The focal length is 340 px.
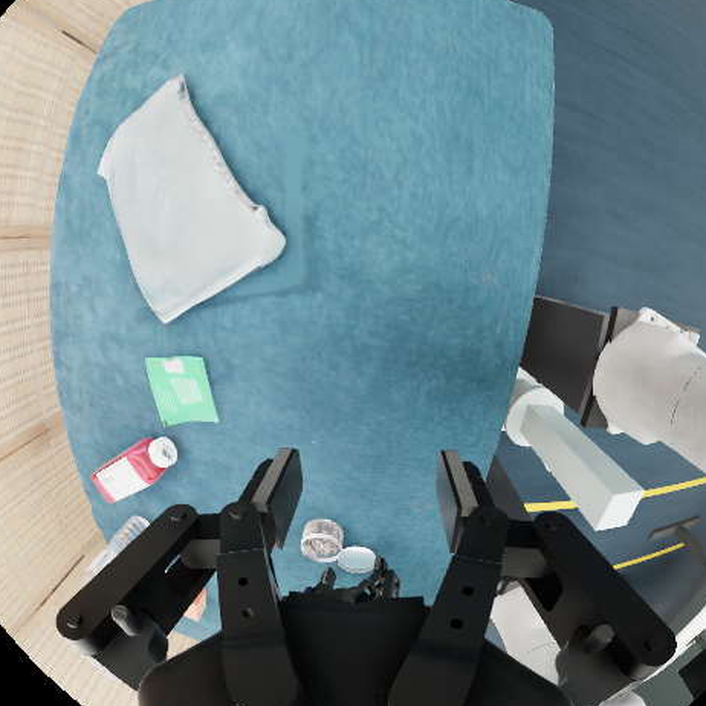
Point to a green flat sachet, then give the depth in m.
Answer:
[179,381], 0.407 m

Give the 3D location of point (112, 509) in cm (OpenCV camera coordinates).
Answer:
(-48.7, 32.3, 51.3)

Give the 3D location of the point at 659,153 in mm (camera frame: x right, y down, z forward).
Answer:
(1302, -829, 820)

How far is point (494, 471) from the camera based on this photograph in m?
0.86

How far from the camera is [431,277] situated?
354mm

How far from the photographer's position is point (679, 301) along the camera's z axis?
3.242 ft

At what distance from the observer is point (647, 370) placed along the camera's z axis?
0.28m

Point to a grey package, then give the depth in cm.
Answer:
(202,240), 34.0 cm

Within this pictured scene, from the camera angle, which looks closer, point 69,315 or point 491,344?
point 491,344

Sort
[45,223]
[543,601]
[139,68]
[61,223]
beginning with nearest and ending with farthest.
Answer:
[543,601], [139,68], [61,223], [45,223]

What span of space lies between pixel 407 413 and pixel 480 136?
1.110 ft

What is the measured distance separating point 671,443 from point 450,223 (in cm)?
35.2

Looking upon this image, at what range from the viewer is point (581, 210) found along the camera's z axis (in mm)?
947

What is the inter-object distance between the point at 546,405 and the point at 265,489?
0.84 metres

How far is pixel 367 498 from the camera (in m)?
0.44

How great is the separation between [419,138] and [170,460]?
1.689 feet

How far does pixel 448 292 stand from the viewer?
35.7 centimetres

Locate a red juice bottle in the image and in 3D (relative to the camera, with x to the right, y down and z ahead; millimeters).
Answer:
[130,474], at (-325, 182, 400)

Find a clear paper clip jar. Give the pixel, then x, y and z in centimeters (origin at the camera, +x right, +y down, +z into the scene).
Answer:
(327, 529), at (-4.0, 25.0, 43.5)

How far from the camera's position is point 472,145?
0.31m

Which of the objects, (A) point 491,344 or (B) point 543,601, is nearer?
(B) point 543,601
